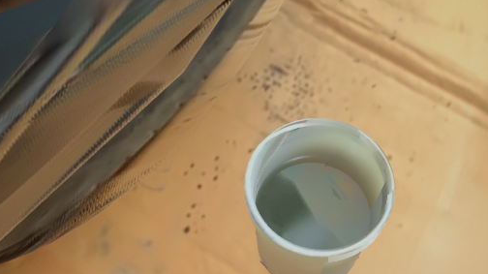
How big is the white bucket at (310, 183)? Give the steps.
Physical size ≈ 12.0 cm
Edge pixels: (253, 152), (368, 245)
Apparent size = √((368 - 253)² + (245 - 152)²) = 148 px
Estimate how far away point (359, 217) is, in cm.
66.7
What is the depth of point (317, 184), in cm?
67.8
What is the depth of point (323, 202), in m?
0.671
